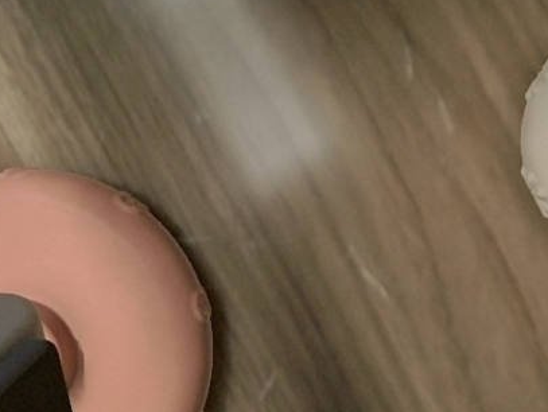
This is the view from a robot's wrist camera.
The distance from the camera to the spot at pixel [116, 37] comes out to 22.4 cm.
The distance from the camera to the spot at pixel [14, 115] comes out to 23.0 cm.
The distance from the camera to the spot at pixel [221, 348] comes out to 22.8 cm.
